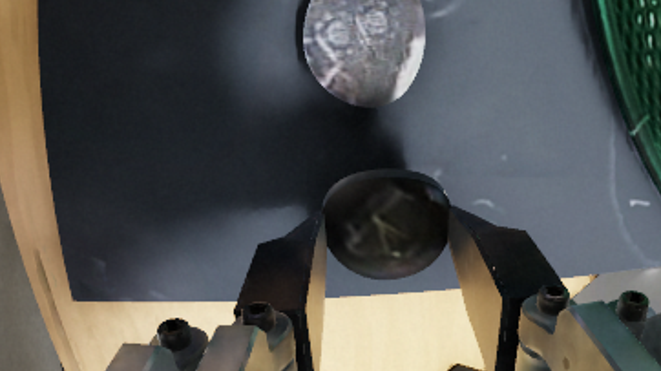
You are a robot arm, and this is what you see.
(1) narrower than 0.06 meters, the dark round watch at [373, 236]?
Solution: yes
(2) depth of the dark round watch at [373, 236]
No need to be exact.
Solution: I'd say 0.14 meters.
